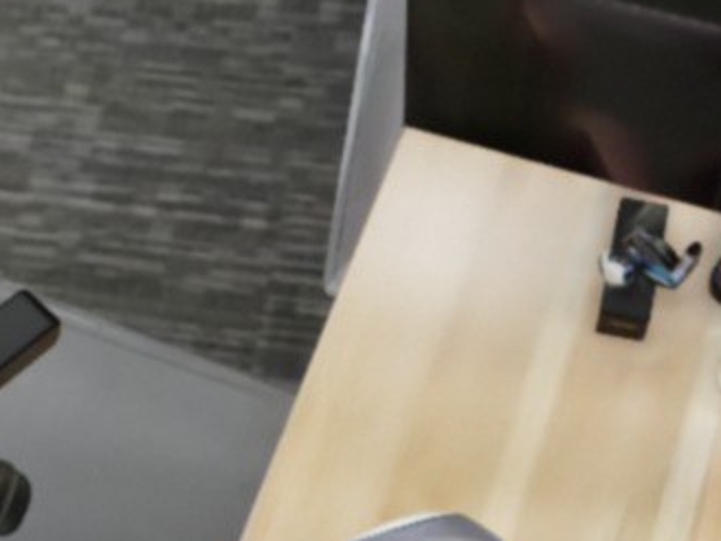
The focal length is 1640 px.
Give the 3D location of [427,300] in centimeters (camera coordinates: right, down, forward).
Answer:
(5.8, 2.6, 145.8)

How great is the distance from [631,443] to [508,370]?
11.7 cm

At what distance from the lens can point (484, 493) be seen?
1.37 meters

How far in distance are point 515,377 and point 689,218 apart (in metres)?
0.22

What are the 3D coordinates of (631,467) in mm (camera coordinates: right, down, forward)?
(221, 160, 1383)

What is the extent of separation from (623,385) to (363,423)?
0.22m

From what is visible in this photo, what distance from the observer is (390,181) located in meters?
1.52

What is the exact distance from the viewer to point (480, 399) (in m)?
1.41

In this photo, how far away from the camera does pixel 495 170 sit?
1523 mm

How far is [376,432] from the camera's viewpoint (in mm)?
1398

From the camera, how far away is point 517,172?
4.992 feet

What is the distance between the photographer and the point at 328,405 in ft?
4.62

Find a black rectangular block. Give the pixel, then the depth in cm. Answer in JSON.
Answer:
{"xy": [634, 232], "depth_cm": 140.3}

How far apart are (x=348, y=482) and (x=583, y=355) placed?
0.761 feet

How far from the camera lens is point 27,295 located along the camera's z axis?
0.98m
